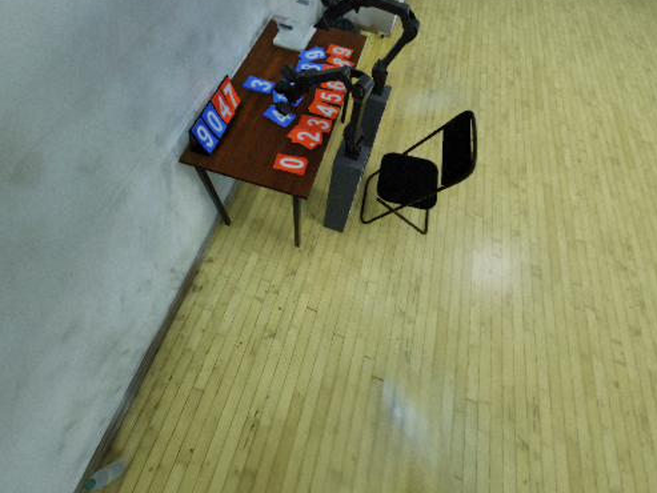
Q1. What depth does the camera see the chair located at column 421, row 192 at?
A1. 176cm.

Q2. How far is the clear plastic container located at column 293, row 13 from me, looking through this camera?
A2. 155cm.

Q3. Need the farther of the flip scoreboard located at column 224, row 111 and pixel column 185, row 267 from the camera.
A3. Pixel column 185, row 267.

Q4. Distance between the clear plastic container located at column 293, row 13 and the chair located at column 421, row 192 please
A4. 131cm.

